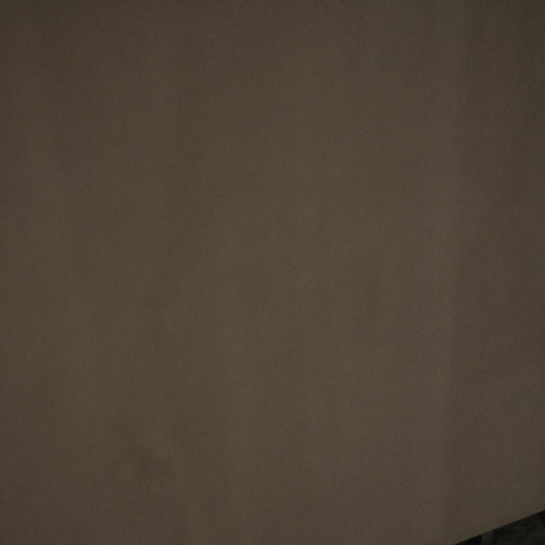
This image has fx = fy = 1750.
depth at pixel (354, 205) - 40.1 cm
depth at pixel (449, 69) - 38.5 cm
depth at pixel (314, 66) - 36.9 cm
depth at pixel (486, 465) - 49.1 cm
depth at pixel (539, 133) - 41.1 cm
